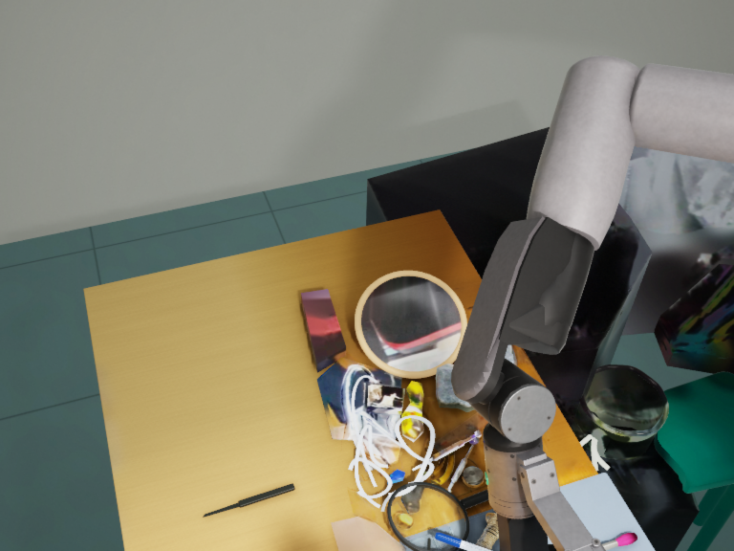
nearest pick (the small box located at <380, 396>, the rounded container located at <625, 389>):
the small box
nearest pick (point <517, 428>, the dark red box located at <320, 335>):
point <517, 428>
point <360, 388> camera depth:
1.125 m
point <112, 395> ↔ the dark blue flat slab located at <340, 389> distance:
0.310 m
the dark blue flat slab located at <340, 389> observed depth:
1.124 m
distance camera to the round table mirror located at <388, 328>:
1.163 m
point <386, 481> camera depth:
1.031 m
depth reading for point <339, 321>:
1.216 m
